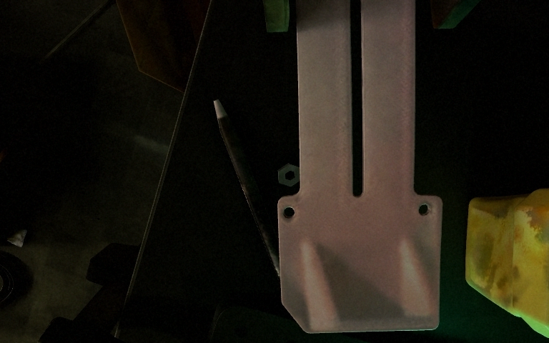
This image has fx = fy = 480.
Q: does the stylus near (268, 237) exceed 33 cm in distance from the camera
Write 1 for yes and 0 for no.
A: 0
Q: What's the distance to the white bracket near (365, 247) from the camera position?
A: Approx. 17.0 cm.
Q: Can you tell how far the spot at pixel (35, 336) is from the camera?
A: Approx. 104.5 cm.
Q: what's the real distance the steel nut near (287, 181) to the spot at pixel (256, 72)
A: Approx. 5.3 cm.
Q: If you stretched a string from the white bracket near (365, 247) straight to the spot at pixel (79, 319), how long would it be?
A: Approx. 14.7 cm.
